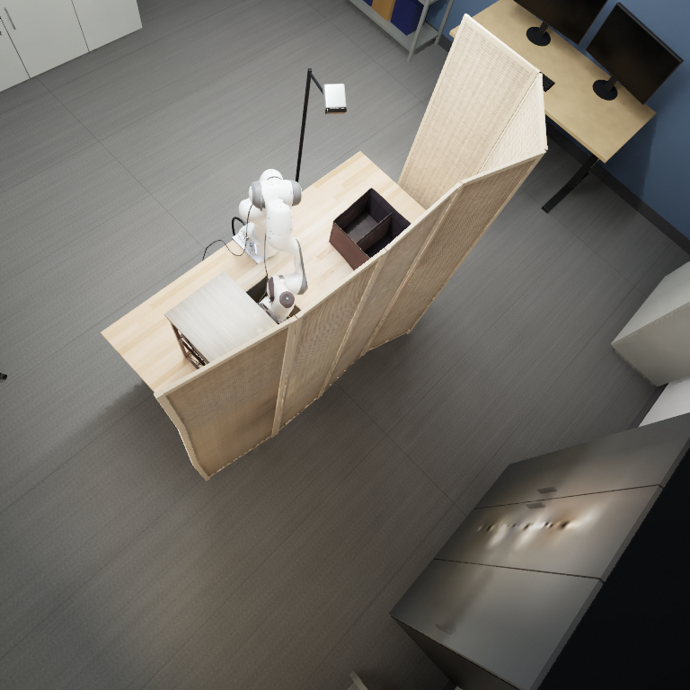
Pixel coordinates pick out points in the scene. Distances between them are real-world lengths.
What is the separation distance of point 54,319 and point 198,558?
1736mm

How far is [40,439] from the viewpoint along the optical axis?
2858 mm

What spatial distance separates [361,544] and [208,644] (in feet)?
3.19

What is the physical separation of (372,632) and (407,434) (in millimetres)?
1164

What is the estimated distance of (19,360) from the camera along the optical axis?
9.831 feet

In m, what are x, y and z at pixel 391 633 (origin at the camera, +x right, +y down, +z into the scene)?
(0.263, 1.643, 2.801)

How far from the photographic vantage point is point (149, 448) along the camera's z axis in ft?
9.65

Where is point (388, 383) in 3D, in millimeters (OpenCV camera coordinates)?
(296, 260, 3348)

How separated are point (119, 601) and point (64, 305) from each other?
1.81 meters

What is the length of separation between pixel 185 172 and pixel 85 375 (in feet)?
5.48

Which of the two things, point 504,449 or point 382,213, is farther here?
point 504,449

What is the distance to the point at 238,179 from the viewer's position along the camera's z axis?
3741 millimetres

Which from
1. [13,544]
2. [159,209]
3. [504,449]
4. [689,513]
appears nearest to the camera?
[689,513]

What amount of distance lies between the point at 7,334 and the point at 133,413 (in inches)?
36.66

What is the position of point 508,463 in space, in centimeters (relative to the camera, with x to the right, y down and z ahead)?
(108.8, 78.8, 328.6)

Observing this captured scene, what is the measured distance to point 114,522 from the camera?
276.9 cm

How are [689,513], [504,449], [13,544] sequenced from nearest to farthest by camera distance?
[689,513] < [13,544] < [504,449]

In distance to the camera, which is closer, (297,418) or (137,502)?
(137,502)

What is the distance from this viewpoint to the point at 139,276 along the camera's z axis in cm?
332.4

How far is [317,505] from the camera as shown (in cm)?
298.5

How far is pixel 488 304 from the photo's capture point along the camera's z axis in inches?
146.20

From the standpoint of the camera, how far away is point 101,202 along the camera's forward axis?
347.6 centimetres

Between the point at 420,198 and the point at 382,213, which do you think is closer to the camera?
the point at 382,213
